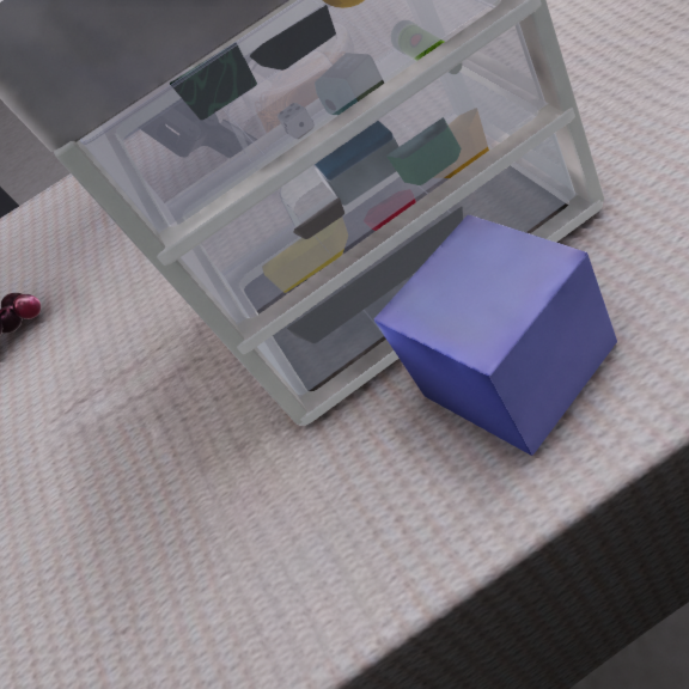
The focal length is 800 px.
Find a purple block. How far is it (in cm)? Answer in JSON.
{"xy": [494, 306], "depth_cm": 34.1}
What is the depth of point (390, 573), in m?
0.353
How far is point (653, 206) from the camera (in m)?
0.436
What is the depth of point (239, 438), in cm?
44.2
